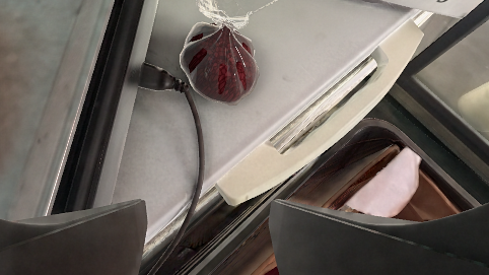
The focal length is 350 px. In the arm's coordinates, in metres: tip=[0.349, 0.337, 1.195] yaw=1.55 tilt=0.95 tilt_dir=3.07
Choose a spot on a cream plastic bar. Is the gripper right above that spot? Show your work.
Cream plastic bar: at (234, 189)
Going straight down, the gripper lands at: (180, 252)
Offset right in the image ≈ 0.040 m
Offset up in the image ≈ 0.041 m
Image right, in the arm's axes = (cos(yaw), sin(yaw)) = (cos(1.55), sin(1.55)) = (0.021, 1.000)
Image up, in the arm's axes = (-sin(yaw), cos(yaw)) = (-1.000, 0.021)
Move = offset right × image right + offset up × image up = 0.040 × (0.021, 1.000) + 0.041 × (-1.000, 0.021) = (-0.040, 0.041) m
Goal = tip + move = (0.349, 0.337) + (-0.040, 0.041) = (0.309, 0.378) m
Length of the move = √((-0.040)² + 0.041²) = 0.057 m
Lined up (within 0.02 m)? 0.057 ≥ 0.02, so no
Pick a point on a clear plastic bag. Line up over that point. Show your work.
Clear plastic bag: at (229, 62)
Going straight down, the gripper lands at: (180, 252)
Offset right in the image ≈ 0.028 m
Offset up in the image ≈ 0.131 m
Image right, in the arm's axes = (cos(yaw), sin(yaw)) = (cos(1.55), sin(1.55)) = (0.021, 1.000)
Image up, in the arm's axes = (-sin(yaw), cos(yaw)) = (-1.000, 0.021)
Move = offset right × image right + offset up × image up = 0.028 × (0.021, 1.000) + 0.131 × (-1.000, 0.021) = (-0.130, 0.031) m
Goal = tip + move = (0.349, 0.337) + (-0.130, 0.031) = (0.219, 0.368) m
Length of the move = √((-0.130)² + 0.031²) = 0.134 m
Lined up to begin with (within 0.02 m)? 0.134 ≥ 0.02, so no
